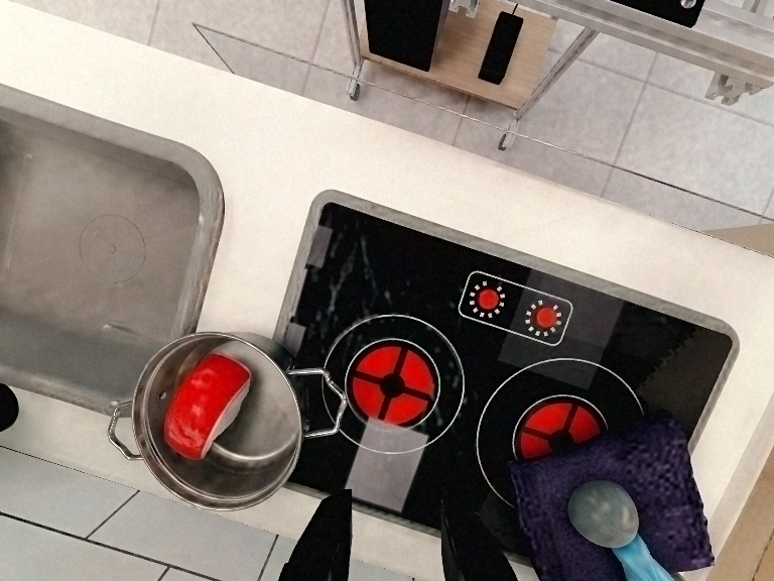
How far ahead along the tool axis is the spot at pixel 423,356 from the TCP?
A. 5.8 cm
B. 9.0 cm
A

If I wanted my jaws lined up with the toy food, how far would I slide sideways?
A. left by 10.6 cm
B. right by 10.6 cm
A

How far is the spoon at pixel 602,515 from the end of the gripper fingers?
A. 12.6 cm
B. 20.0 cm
A

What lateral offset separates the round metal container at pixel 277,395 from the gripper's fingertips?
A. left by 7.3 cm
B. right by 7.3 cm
A

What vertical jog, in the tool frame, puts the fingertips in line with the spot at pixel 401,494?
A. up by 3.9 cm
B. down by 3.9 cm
B

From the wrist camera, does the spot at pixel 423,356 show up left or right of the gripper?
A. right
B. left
A

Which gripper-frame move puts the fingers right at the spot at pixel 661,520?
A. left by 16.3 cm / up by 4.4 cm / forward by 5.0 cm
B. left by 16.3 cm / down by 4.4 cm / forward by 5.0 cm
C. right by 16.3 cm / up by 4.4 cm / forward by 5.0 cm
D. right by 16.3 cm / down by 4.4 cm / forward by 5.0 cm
D

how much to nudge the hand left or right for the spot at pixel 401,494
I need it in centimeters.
right by 0.6 cm

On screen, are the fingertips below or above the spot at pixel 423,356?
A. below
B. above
A

